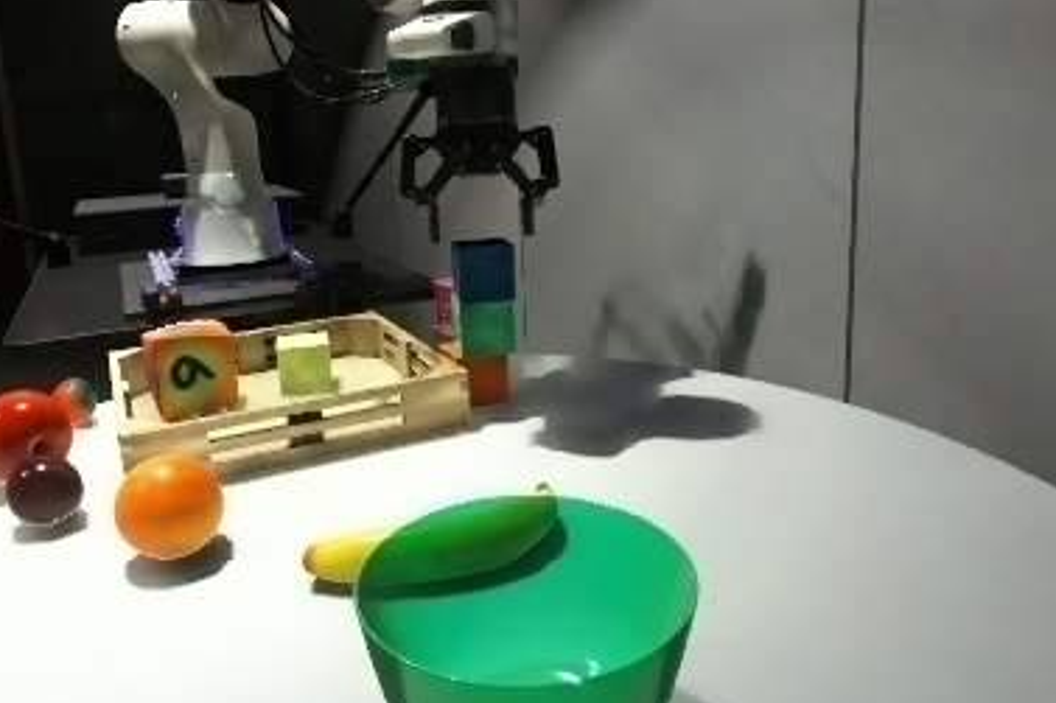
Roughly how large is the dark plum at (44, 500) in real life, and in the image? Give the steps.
Physical size ≈ 4.9 cm
Edges: (44, 457), (44, 525)
Apparent size = 525 - 457 = 68 px
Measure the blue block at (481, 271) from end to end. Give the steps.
Physical size ≈ 6.5 cm
Edges: (450, 271), (515, 271)
Apparent size = 515 - 450 = 65 px
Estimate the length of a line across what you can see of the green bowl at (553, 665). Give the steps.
Physical size ≈ 12.6 cm
Edges: (366, 651), (683, 651)
Apparent size = 683 - 366 = 317 px
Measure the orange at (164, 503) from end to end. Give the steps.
Physical size ≈ 6.8 cm
Edges: (132, 470), (204, 543)
Apparent size = √((204 - 132)² + (543 - 470)²) = 103 px
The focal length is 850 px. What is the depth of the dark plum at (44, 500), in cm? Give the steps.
Depth = focal length × physical size / apparent size = 850 × 4.9 / 68 = 61.2 cm
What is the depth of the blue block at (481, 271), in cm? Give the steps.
Depth = focal length × physical size / apparent size = 850 × 6.5 / 65 = 85.0 cm
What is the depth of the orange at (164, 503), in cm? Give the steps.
Depth = focal length × physical size / apparent size = 850 × 6.8 / 103 = 56.1 cm
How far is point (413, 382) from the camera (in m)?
0.754
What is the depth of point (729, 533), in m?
0.569
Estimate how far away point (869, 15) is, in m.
1.304
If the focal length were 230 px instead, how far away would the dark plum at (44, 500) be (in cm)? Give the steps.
Depth = focal length × physical size / apparent size = 230 × 4.9 / 68 = 16.6 cm
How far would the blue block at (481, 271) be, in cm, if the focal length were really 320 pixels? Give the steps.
Depth = focal length × physical size / apparent size = 320 × 6.5 / 65 = 32.0 cm
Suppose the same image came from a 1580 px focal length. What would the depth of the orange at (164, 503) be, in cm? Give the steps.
Depth = focal length × physical size / apparent size = 1580 × 6.8 / 103 = 104.3 cm
